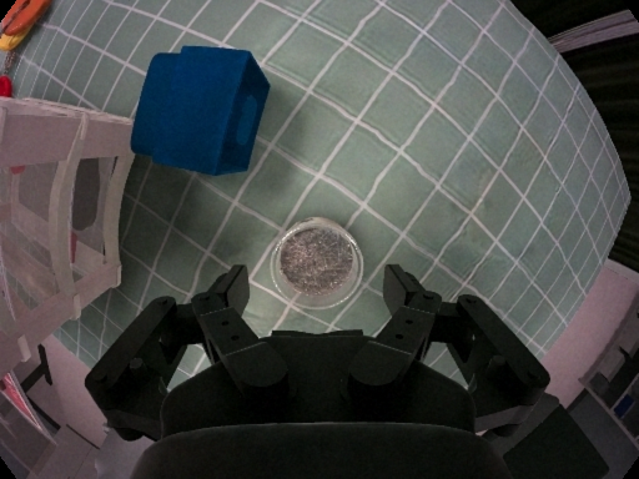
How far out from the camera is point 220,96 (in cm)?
10.7

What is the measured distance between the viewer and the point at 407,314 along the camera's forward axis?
0.08 meters

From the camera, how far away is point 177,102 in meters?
0.11

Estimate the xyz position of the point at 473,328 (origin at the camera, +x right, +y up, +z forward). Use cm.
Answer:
(5.7, -3.3, 8.4)

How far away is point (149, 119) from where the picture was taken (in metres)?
0.11

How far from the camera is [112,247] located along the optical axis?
178 mm

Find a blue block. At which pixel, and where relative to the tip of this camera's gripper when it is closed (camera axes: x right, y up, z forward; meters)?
[182,92], offset (-0.065, 0.094, -0.047)

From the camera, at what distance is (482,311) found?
89mm

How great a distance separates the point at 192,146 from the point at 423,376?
0.13 metres

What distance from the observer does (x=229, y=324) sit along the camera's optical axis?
0.08 meters

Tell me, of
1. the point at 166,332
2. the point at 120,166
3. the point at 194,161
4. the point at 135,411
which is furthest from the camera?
the point at 120,166

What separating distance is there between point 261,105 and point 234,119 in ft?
0.16

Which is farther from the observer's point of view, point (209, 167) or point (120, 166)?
point (120, 166)

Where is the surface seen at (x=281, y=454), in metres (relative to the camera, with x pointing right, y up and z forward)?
(-0.004, -0.022, 0.021)

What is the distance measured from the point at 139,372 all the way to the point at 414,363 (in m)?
0.08

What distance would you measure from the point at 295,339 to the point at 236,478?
63mm

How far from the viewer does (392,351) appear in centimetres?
6.2

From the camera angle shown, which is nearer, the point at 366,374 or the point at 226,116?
the point at 366,374
